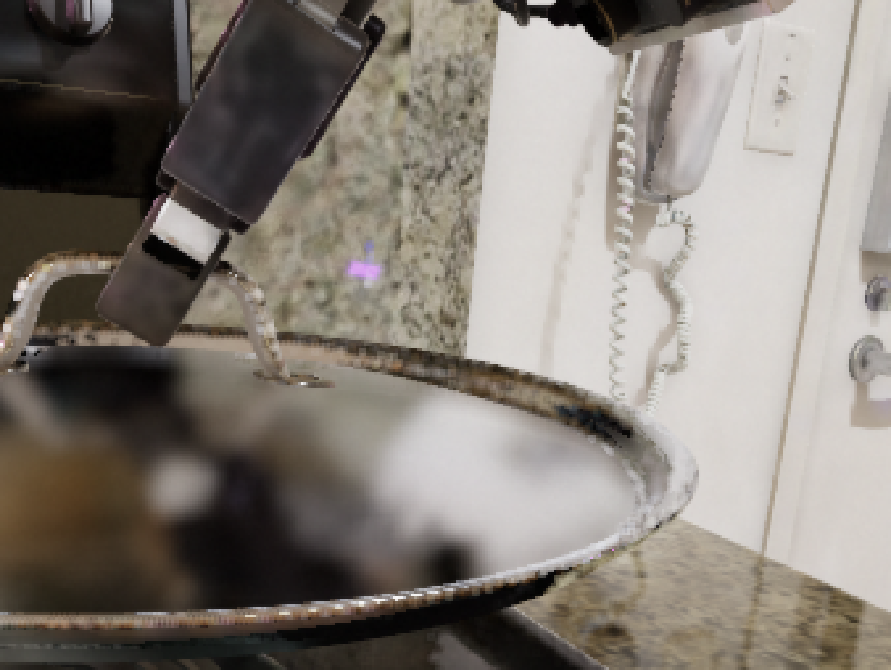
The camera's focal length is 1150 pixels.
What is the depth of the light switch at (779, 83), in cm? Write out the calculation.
Actual span ≈ 11.5 cm
Edge pixels: (768, 152), (789, 24)
Span in the image = √((789 − 768)² + (152 − 24)²) = 130 px
Depth = focal length × actual span ÷ span in the image = 1150 × 11.5 ÷ 130 = 101.7 cm
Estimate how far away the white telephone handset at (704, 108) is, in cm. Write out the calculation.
Actual span ≈ 4.5 cm
Edge pixels: (672, 100), (724, 113)
Span in the image = √((724 − 672)² + (113 − 100)²) = 54 px
Depth = focal length × actual span ÷ span in the image = 1150 × 4.5 ÷ 54 = 95.8 cm
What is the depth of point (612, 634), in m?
0.548
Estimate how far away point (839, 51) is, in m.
1.106
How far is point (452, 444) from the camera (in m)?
0.310
